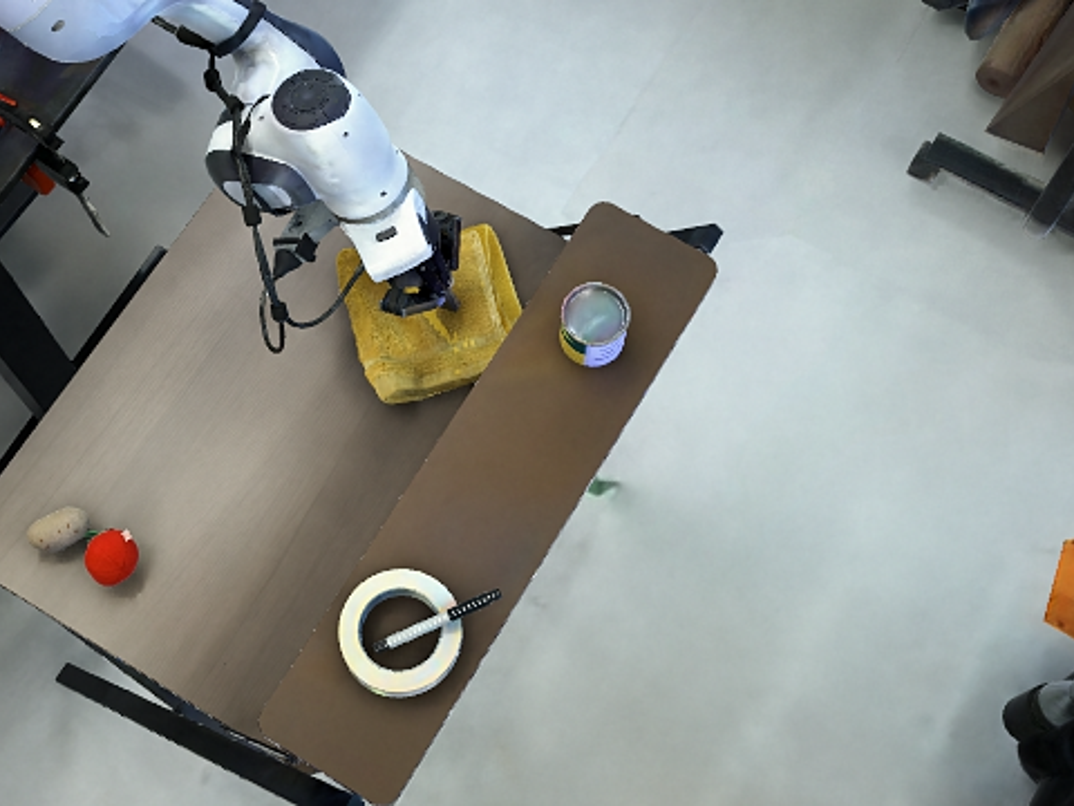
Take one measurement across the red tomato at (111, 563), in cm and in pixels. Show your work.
Actual span ≈ 5.7 cm
Edges: (109, 528), (113, 586)
Span in pixels = √((113 − 109)² + (586 − 528)²) = 58 px
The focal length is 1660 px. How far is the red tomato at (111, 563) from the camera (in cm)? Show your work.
Distance = focal length × actual span ÷ span in pixels = 1660 × 5.7 ÷ 58 = 163.1 cm
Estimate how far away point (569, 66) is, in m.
2.707
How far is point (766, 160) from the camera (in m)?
2.650
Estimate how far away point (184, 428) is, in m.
1.734
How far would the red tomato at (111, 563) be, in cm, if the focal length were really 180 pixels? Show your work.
Distance = focal length × actual span ÷ span in pixels = 180 × 5.7 ÷ 58 = 17.7 cm
